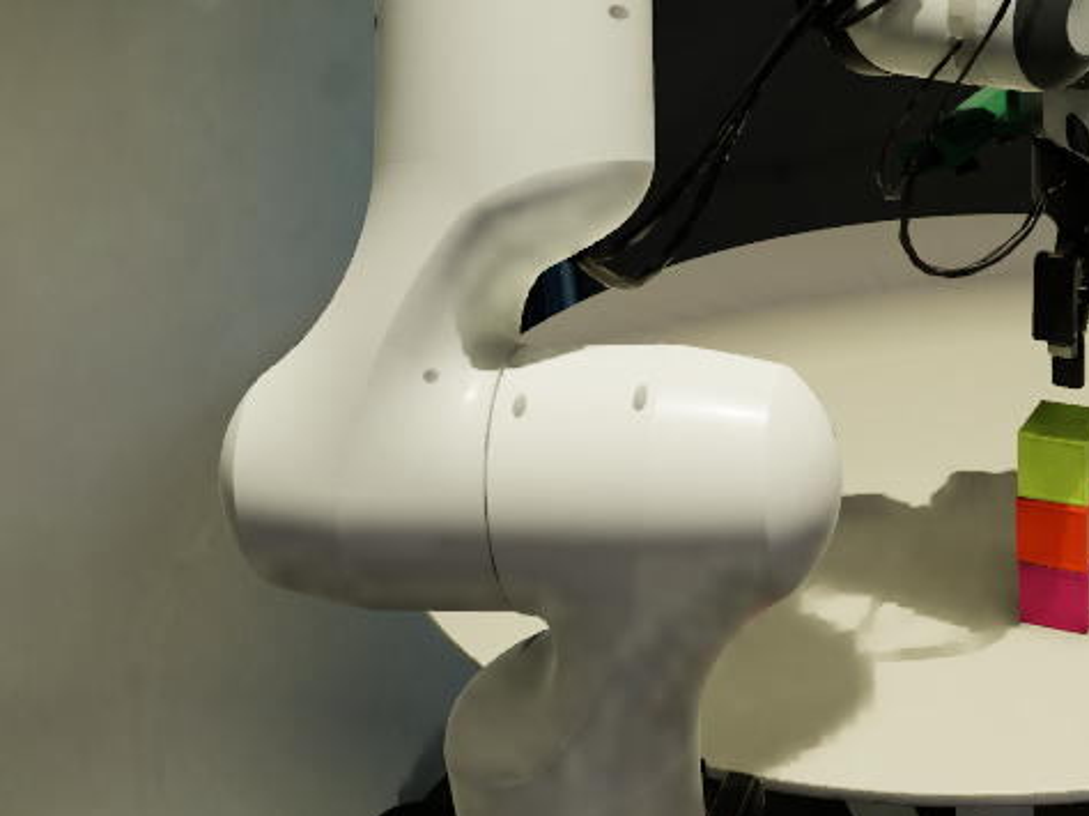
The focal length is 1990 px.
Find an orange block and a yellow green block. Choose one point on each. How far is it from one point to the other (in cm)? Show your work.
Orange block: pixel (1062, 525), depth ≈ 140.2 cm
Yellow green block: pixel (1074, 451), depth ≈ 137.2 cm
Difference in the image plane ≈ 5.2 cm
Depth difference = 140.2 − 137.2 = 3.0 cm
Total distance = √(difference in the image plane² + depth difference²) = √(5.2² + 3.0²) = 6.0 cm
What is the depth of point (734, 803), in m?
1.26
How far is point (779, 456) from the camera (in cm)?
75.4
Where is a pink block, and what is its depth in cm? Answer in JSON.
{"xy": [1067, 596], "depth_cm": 143.0}
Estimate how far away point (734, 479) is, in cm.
75.0
